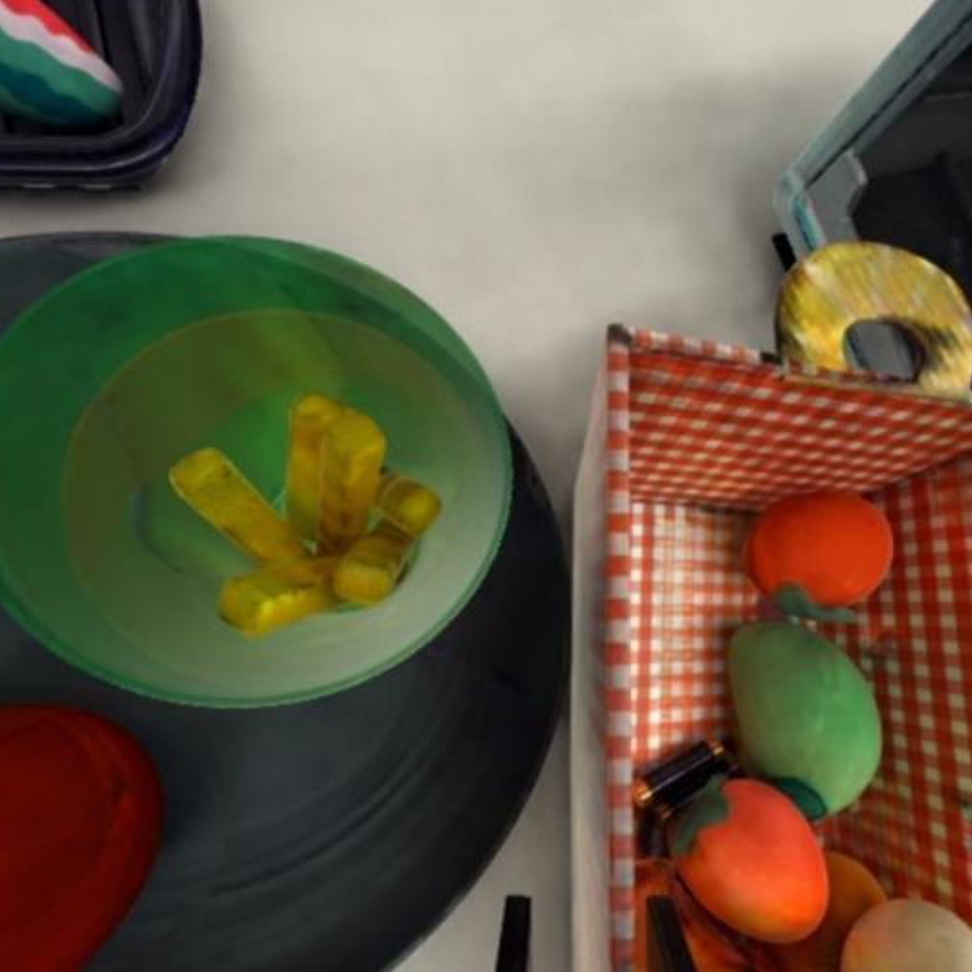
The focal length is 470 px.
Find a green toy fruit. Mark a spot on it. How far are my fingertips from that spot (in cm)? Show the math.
Where the fingertips would meet: pixel (588, 930), depth: about 12.7 cm
Green toy fruit: pixel (803, 728), depth: about 18.0 cm
Ahead = object depth - fingertip depth = 18.0 - 12.7 = 5.3 cm
Right of the fingertips: about 8.7 cm
Down from the fingertips: about -3.5 cm
Distance = sqrt(ahead^2 + right^2 + down^2) = sqrt(5.3^2 + 8.7^2 + (-3.5)^2) = 10.8 cm
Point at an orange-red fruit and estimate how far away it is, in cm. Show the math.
Location: (766, 837)
Opposite edges: (707, 908), (802, 813)
Span in the image = sqrt((802 - 707)^2 + (908 - 813)^2) = 134 px
Physical span: about 4.8 cm
Depth = focal length * physical span / span in the image = 470 * 4.8 / 134 = 16.8 cm
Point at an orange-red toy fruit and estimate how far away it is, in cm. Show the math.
Location: (783, 544)
Opposite edges: (787, 613), (846, 493)
Span in the image = sqrt((846 - 787)^2 + (613 - 493)^2) = 134 px
Physical span: about 5.3 cm
Depth = focal length * physical span / span in the image = 470 * 5.3 / 134 = 18.6 cm
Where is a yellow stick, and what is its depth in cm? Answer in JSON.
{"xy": [409, 502], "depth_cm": 11.9}
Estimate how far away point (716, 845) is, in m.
0.166
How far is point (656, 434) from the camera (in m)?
0.167
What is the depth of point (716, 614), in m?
0.229
